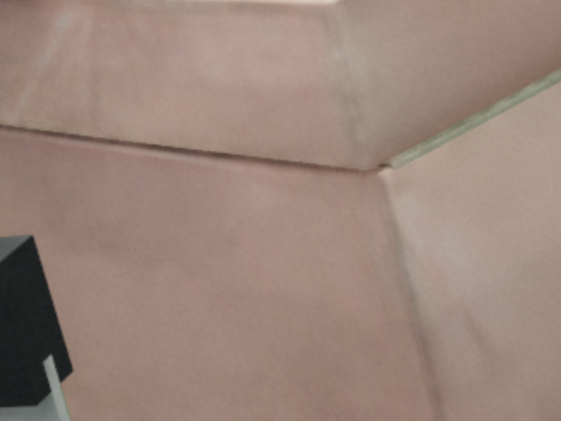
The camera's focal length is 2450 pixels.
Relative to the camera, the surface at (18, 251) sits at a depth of 0.33 m.
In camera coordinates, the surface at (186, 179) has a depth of 0.42 m.
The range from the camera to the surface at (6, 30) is 0.45 m.
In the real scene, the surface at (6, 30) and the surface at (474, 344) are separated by 0.11 m, point to point.
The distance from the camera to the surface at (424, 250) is 0.39 m.
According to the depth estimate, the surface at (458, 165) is 0.39 m from the camera.
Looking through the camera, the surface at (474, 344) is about 0.40 m away.
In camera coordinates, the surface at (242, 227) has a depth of 0.41 m.
